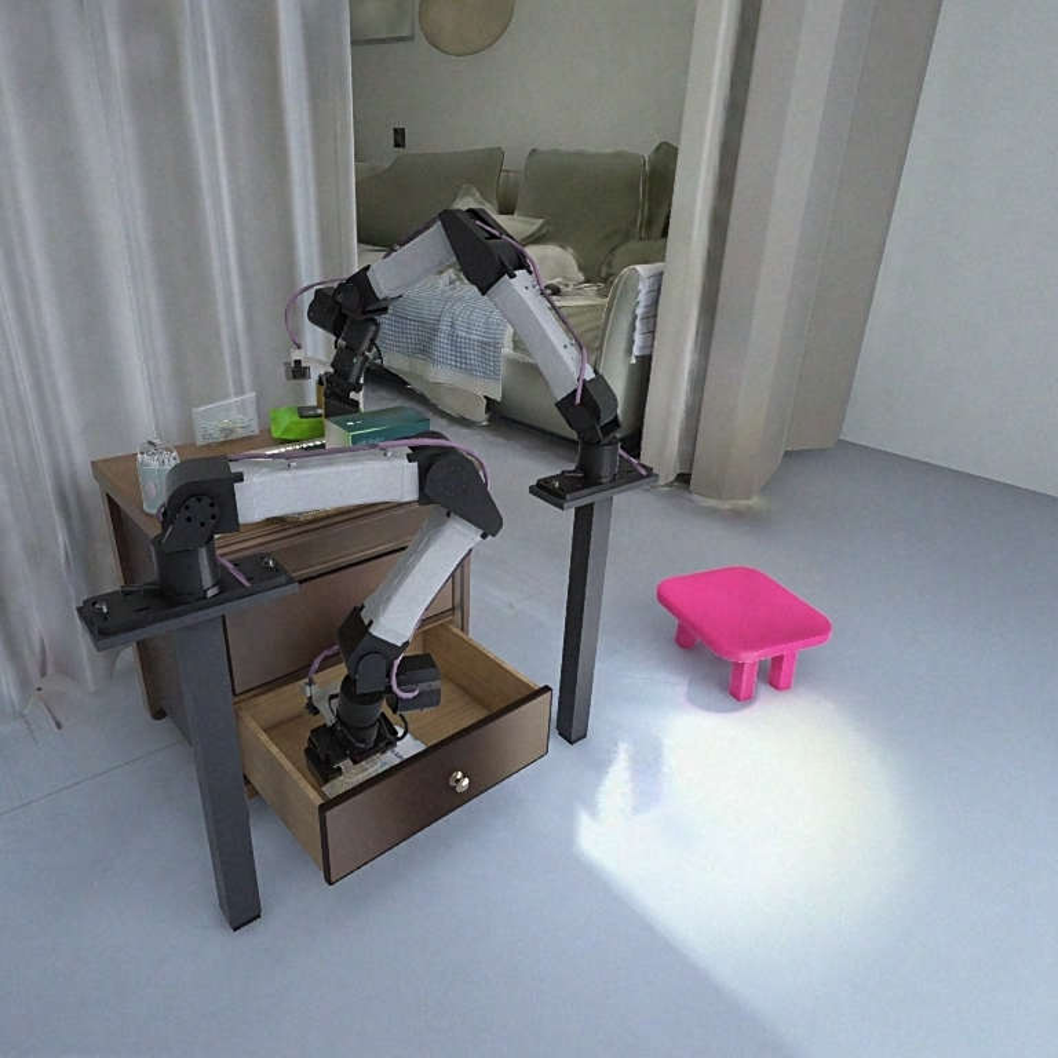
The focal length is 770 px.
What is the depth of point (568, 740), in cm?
141.2
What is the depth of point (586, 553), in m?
1.241
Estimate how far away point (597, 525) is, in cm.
122.2
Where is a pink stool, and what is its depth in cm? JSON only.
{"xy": [751, 616], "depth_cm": 156.0}
